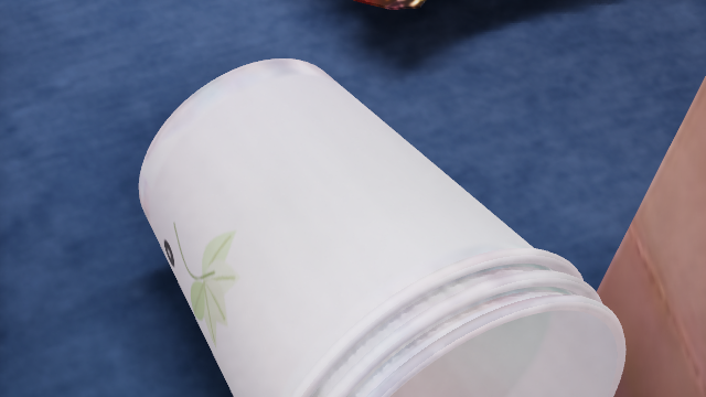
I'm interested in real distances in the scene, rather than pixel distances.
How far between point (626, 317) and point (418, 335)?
7.5 centimetres

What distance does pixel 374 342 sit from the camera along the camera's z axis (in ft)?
0.965

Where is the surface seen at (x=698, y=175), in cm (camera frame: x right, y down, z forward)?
(6.6, -0.4, 30.8)

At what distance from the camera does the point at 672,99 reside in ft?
1.417

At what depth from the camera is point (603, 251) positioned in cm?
39.9

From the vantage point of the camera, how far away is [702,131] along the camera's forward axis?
305 millimetres

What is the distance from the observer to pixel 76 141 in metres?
0.399

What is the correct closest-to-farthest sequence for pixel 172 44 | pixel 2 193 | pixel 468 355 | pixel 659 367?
1. pixel 659 367
2. pixel 468 355
3. pixel 2 193
4. pixel 172 44

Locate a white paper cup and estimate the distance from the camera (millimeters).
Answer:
[300,183], 322 millimeters

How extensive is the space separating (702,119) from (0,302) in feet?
0.538

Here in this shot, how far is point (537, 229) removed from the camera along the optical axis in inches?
15.77

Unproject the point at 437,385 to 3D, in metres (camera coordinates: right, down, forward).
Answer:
(0.019, 0.042, 0.362)

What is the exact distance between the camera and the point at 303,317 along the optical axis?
30.4 cm

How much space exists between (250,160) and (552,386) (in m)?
0.081

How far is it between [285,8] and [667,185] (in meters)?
0.146

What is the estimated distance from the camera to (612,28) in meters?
0.445

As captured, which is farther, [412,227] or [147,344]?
[147,344]
